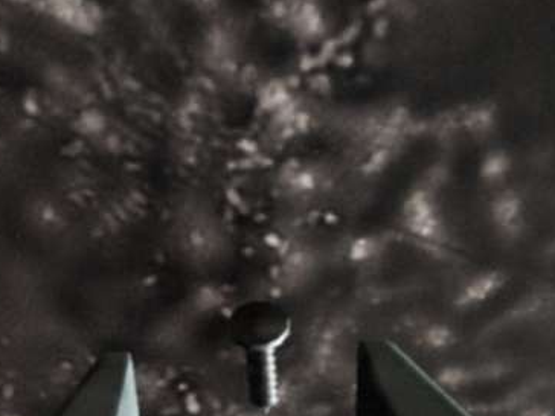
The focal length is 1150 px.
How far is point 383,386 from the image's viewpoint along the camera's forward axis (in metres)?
0.099

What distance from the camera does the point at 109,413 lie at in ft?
0.312

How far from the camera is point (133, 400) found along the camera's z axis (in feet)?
0.368

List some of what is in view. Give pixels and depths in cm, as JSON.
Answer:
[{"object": "screw", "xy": [252, 326], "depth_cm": 12.3}]

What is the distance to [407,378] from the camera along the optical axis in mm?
101
